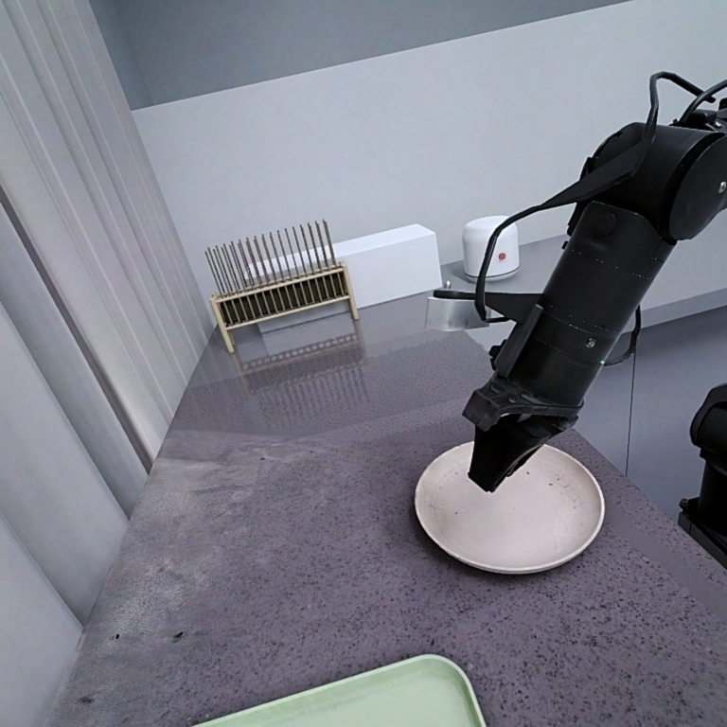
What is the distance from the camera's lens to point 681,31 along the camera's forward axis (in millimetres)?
1272

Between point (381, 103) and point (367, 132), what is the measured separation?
0.08 m

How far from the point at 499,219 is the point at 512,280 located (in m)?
0.16

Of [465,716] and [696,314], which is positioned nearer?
[465,716]

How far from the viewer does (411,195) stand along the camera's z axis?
52.64 inches

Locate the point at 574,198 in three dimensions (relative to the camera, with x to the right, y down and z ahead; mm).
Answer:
(118, -93, 250)

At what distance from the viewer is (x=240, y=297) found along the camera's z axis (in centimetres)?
109.4

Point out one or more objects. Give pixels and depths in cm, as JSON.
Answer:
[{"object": "dish rack", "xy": [228, 310], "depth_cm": 109.9}]

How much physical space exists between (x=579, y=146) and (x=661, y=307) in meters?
0.73

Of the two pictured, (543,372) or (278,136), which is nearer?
(543,372)

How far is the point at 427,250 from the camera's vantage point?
3.902 ft

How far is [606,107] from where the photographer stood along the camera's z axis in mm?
1324

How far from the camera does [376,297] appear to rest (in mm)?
1220

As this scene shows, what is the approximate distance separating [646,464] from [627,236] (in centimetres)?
120.2

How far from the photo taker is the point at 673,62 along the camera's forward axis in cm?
130.3

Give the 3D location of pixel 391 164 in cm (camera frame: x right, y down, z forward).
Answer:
(8.1, -57.7, 129.2)

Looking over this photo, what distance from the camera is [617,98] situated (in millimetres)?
1319
